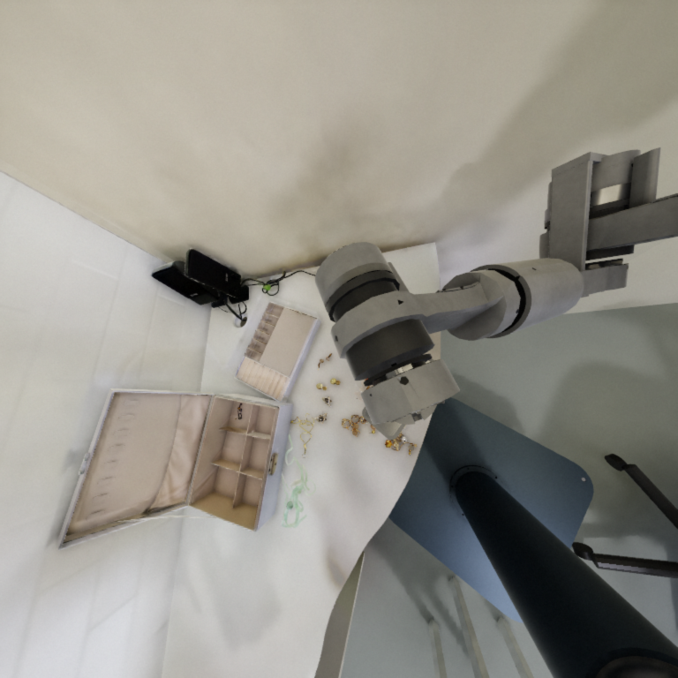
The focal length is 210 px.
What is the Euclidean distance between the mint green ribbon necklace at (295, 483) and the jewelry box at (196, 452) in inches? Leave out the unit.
9.0
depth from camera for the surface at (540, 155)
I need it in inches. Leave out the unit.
12.4
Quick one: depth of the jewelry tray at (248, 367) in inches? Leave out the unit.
20.6
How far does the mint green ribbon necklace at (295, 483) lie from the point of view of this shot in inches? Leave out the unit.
17.4
